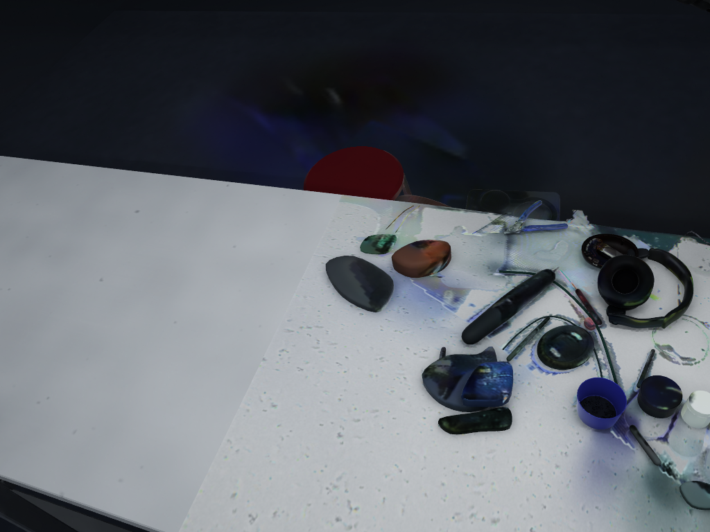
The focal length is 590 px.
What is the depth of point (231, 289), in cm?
115.1
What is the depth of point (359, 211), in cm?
123.6
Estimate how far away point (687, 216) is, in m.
2.035
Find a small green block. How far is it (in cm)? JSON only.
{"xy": [375, 244], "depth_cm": 116.2}
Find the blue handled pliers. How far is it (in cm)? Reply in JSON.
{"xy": [518, 224], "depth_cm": 113.0}
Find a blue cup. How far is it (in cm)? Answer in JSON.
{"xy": [604, 413], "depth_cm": 87.0}
